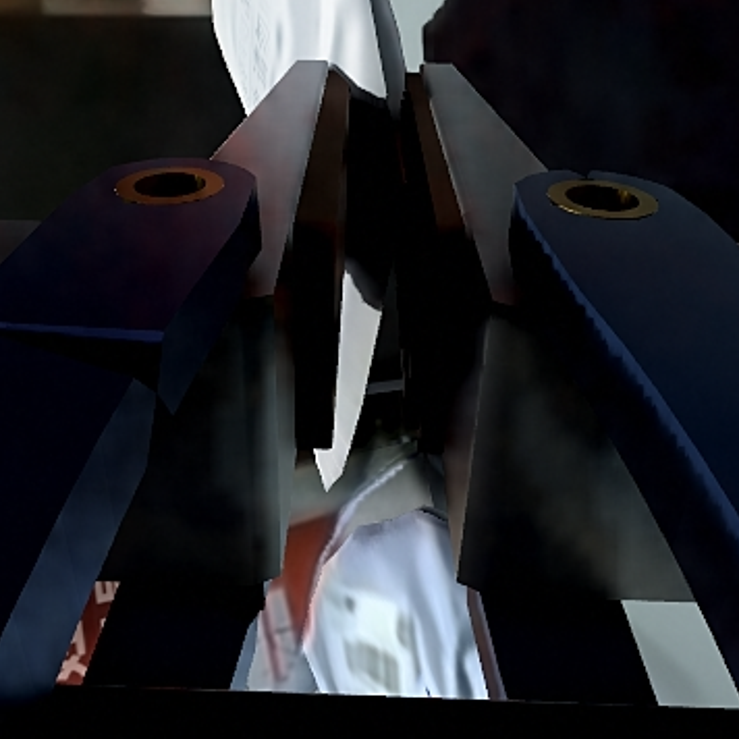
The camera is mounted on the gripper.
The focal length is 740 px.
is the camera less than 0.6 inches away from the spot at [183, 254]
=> No.
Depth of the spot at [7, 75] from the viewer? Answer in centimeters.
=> Its depth is about 29.6 centimeters.
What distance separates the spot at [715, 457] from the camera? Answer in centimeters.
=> Around 2.3 centimeters.
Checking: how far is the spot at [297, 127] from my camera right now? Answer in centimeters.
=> 6.7 centimeters from the camera.
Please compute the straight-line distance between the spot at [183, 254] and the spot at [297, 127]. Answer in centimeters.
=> Around 3.8 centimeters, point to point.
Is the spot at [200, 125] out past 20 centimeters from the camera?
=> Yes.
